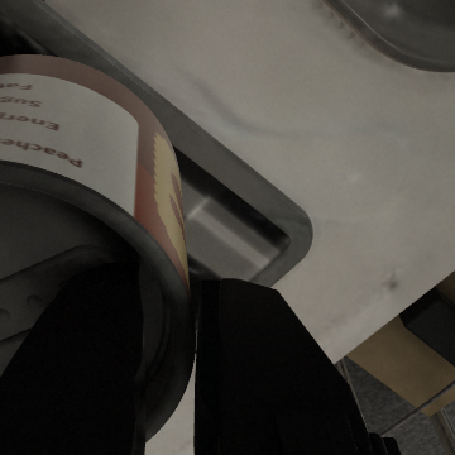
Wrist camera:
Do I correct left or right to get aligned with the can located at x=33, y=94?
Hmm, left.
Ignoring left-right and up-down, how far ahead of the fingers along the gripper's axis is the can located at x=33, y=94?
Close to 0.023 m.
